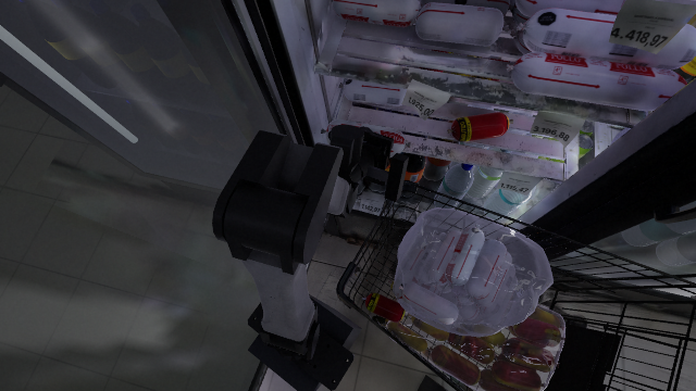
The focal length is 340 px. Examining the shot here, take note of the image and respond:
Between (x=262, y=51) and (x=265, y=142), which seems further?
(x=262, y=51)

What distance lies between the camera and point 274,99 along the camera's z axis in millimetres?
608

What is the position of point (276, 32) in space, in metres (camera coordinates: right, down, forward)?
(-0.112, -0.258, 0.539)

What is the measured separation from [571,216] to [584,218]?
62 mm

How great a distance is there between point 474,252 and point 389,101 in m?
0.463

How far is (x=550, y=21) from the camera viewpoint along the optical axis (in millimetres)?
576

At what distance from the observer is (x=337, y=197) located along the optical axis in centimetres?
50.3

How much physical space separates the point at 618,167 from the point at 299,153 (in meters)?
0.618

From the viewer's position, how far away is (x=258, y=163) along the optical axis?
333 mm

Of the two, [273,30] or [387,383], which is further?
[387,383]

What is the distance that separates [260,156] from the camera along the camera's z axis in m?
0.338

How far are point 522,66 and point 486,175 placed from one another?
1.606ft

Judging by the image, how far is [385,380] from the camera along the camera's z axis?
1.444 metres

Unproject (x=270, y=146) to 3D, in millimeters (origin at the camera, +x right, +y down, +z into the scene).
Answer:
(-79, -50, 346)

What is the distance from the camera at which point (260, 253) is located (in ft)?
1.143

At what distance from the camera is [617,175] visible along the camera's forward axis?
0.661 metres

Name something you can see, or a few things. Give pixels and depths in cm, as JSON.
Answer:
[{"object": "translucent plastic bag", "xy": [529, 274], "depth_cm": 85.2}, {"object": "small red sausage", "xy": [385, 307], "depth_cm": 106.9}, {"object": "black wire shopping cart", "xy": [340, 284], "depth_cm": 84.6}, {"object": "short white sausage", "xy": [477, 24], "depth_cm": 66.3}, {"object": "long white sausage", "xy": [597, 78], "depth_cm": 58.8}]

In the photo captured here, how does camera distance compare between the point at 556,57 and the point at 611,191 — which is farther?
the point at 611,191
